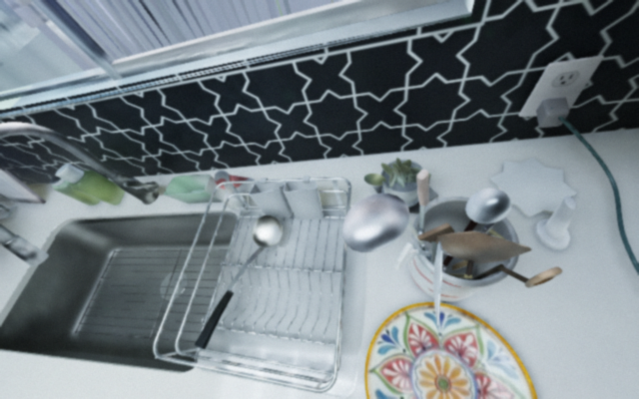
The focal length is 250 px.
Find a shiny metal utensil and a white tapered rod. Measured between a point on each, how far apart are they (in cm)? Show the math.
Shiny metal utensil: at (495, 202), depth ~ 28.3 cm
White tapered rod: at (547, 228), depth ~ 48.7 cm
Gap across the image ~ 25.0 cm
Depth gap = 48.7 - 28.3 = 20.4 cm
Distance = sqrt(gap across the image**2 + depth gap**2) = sqrt(25.0**2 + 20.4**2) = 32.3 cm
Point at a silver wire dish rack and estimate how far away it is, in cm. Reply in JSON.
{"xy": [314, 389], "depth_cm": 36.6}
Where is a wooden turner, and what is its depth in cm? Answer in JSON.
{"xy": [455, 243], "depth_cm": 30.6}
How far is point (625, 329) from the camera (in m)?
0.41
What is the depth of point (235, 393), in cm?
49.8
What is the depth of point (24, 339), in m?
0.78
